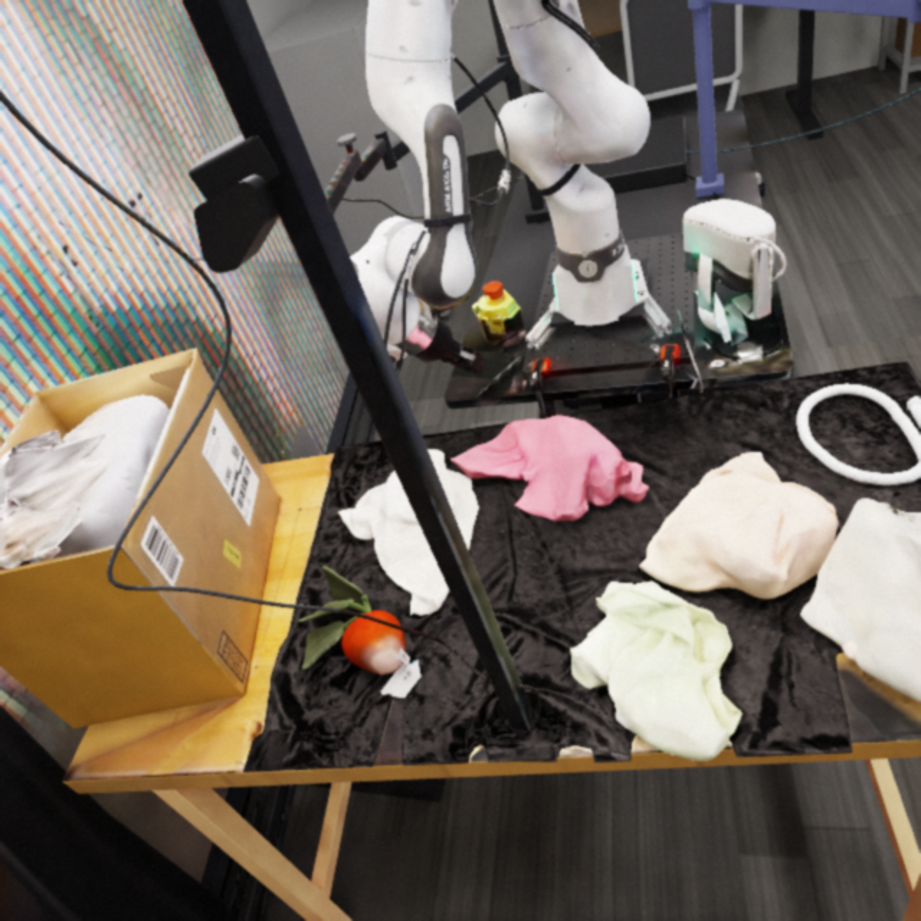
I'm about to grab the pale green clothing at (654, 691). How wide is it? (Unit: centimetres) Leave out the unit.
18.0
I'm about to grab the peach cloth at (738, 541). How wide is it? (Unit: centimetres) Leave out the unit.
18.1
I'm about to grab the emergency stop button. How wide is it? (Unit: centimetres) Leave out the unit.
8.6
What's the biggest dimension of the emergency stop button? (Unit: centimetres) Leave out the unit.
13.1
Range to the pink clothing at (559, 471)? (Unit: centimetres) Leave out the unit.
109.5
